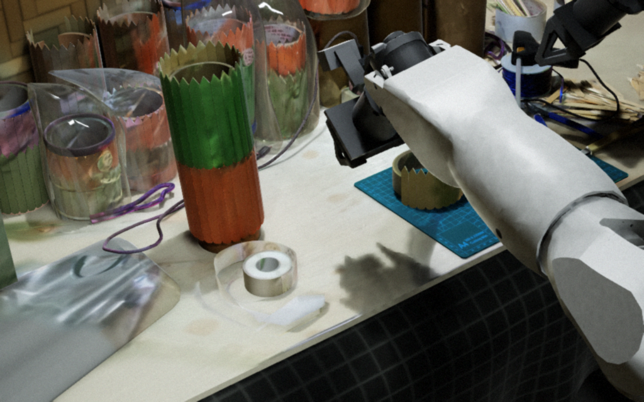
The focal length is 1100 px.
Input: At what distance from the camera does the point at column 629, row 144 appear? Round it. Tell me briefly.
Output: Depth: 5 feet.
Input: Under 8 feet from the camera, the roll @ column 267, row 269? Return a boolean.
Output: true
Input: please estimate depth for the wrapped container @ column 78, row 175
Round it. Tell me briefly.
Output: I'd estimate 5 feet.
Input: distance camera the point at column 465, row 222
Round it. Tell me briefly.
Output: Roughly 5 feet from the viewpoint.
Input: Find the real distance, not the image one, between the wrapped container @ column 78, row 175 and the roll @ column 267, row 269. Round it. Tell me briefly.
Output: My estimate is 1 foot.
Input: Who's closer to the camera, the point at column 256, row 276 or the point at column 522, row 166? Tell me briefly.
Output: Should be the point at column 522, row 166.
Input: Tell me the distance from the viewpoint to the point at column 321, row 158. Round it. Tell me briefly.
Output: The depth is 5 feet.
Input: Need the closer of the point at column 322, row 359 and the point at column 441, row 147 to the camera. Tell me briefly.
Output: The point at column 441, row 147 is closer to the camera.
